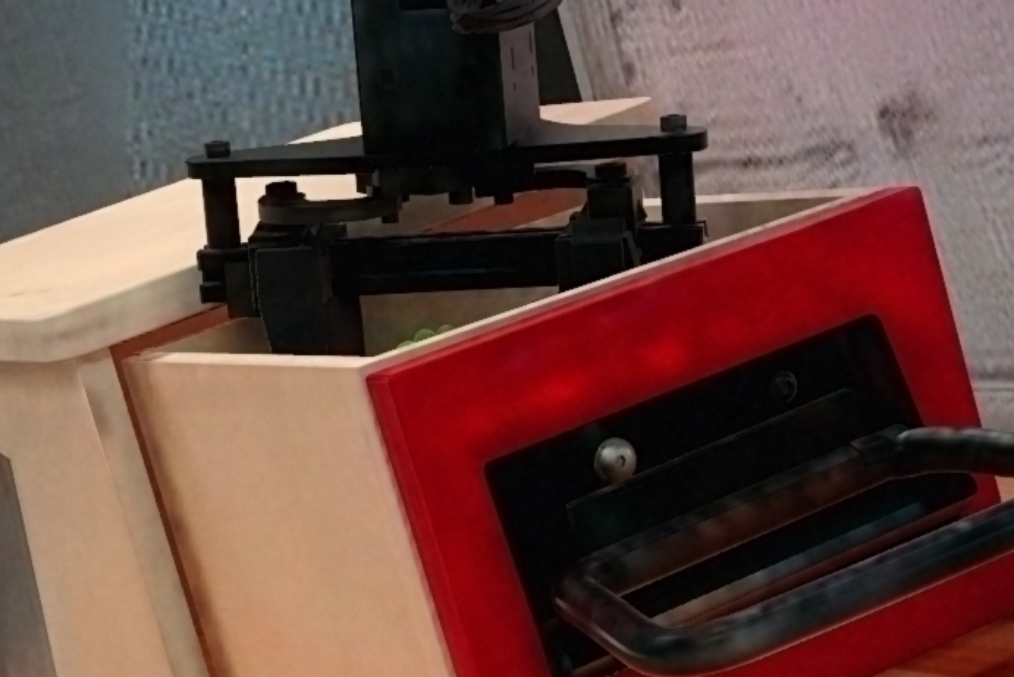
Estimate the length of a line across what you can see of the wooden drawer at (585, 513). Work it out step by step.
True size ≈ 16.3 cm
Edges: (202, 631), (973, 395)
Size in pixels = √((973 − 202)² + (631 − 395)²) = 806 px
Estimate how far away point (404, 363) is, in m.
0.669
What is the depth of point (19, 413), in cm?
79.4
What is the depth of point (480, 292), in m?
0.802
